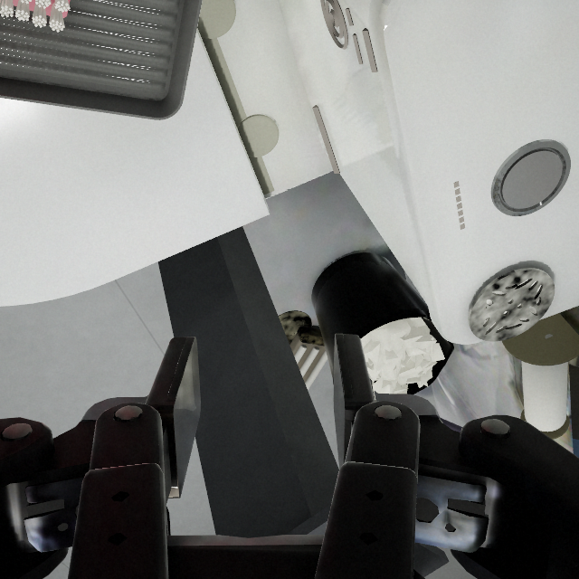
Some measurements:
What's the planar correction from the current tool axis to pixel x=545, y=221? 21.5 centimetres to the right, then 5.6 centimetres down
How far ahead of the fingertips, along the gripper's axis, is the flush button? 35.3 centimetres
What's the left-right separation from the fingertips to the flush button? 19.0 centimetres to the right
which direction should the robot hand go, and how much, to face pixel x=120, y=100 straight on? 7.5 centimetres to the left, then 5.3 centimetres up
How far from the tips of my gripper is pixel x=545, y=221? 44.2 centimetres
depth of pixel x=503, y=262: 56.7 centimetres
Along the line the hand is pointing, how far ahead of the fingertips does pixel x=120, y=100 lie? 17.8 centimetres
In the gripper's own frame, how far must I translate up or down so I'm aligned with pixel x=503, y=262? 9.3 centimetres down
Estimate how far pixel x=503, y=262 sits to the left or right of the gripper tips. 18.6 centimetres to the right
